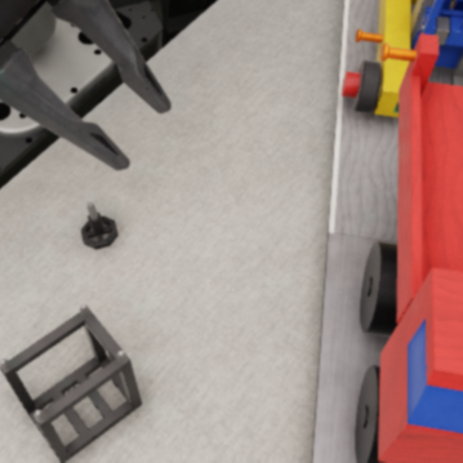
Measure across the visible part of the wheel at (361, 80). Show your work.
Real span ≈ 2.9 cm
Endpoints: (357, 111), (364, 60)
Apparent span = √((364 − 357)² + (111 − 60)²) = 51 px
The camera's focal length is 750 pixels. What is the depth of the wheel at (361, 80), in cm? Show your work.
Distance from the camera = focal length × real span ÷ apparent span = 750 × 2.9 ÷ 51 = 42.6 cm
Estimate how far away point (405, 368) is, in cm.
26.6
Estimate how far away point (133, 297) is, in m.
0.40
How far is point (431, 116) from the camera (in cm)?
33.8
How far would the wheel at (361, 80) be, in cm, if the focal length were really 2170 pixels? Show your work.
Distance from the camera = focal length × real span ÷ apparent span = 2170 × 2.9 ÷ 51 = 123.4 cm
